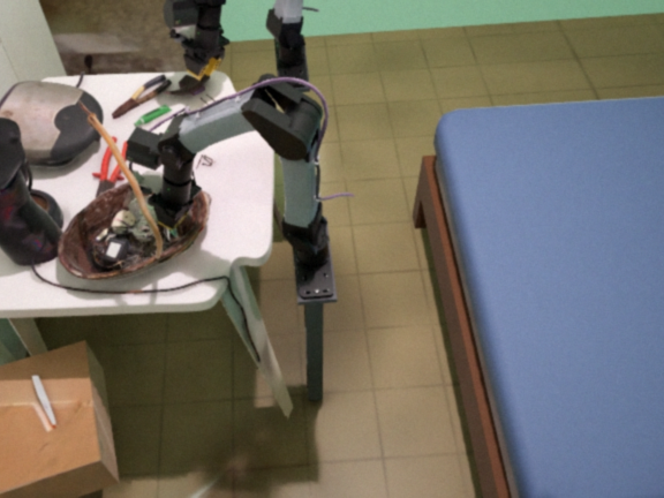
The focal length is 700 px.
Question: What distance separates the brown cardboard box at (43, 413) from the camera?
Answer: The depth is 1.5 m.

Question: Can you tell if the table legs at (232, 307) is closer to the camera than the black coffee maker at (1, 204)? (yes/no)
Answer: No.

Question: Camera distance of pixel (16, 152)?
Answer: Roughly 1.3 m from the viewpoint.

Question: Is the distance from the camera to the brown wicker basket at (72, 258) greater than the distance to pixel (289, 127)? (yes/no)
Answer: Yes.

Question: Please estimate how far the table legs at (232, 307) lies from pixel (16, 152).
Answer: About 0.5 m.

